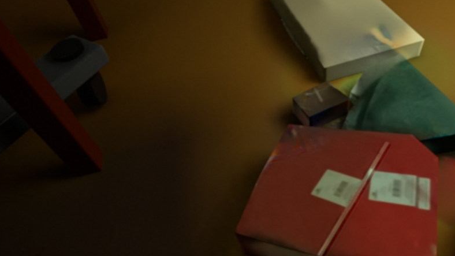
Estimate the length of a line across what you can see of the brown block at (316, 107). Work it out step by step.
Real size ≈ 9.1 cm
Endpoints: (296, 117), (344, 94)
Apparent size = √((344 − 296)² + (117 − 94)²) = 53 px
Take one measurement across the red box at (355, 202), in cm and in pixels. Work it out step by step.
Real size ≈ 22.5 cm
Endpoints: (259, 174), (437, 226)
Apparent size = √((437 − 259)² + (226 − 174)²) = 185 px
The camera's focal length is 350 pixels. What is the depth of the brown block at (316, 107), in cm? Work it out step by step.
Depth = focal length × real size / apparent size = 350 × 9.1 / 53 = 60.1 cm
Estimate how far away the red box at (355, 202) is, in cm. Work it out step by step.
Depth = focal length × real size / apparent size = 350 × 22.5 / 185 = 42.6 cm
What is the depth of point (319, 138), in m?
0.516
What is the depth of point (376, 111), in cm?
56.6
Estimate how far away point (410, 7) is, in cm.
80.7
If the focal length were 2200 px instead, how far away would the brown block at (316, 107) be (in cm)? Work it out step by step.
Depth = focal length × real size / apparent size = 2200 × 9.1 / 53 = 377.7 cm
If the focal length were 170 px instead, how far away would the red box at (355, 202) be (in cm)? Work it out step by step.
Depth = focal length × real size / apparent size = 170 × 22.5 / 185 = 20.7 cm
